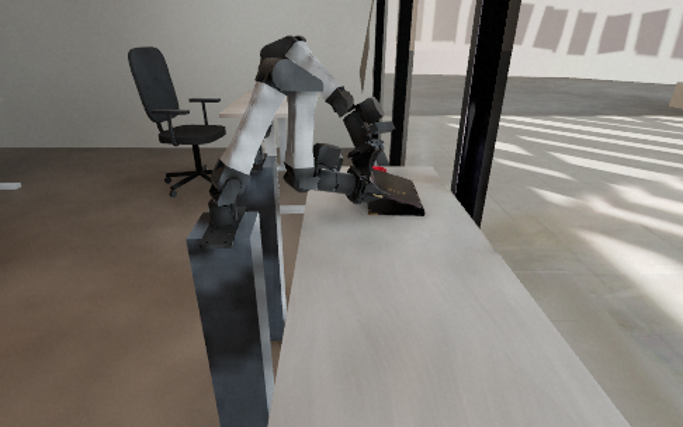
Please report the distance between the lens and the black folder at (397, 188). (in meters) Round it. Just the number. 1.1
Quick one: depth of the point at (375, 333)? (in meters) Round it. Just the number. 0.6
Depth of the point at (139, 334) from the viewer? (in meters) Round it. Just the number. 1.6
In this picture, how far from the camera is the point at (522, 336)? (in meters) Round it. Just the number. 0.6
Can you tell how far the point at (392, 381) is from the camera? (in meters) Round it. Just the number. 0.5
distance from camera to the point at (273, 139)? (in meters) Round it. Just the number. 2.5
